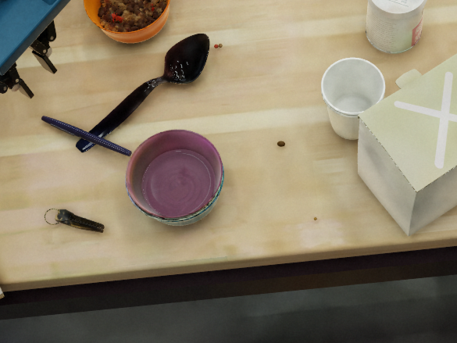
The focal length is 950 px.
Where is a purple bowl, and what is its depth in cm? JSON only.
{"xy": [186, 158], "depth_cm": 121.2}
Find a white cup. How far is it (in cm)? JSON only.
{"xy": [350, 86], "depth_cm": 123.0}
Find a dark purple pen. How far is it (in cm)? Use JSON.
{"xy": [62, 124], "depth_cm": 125.9}
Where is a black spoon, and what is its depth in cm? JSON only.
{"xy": [191, 65], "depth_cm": 128.9}
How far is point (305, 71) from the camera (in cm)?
128.4
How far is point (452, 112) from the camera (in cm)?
107.6
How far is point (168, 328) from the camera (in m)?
2.169
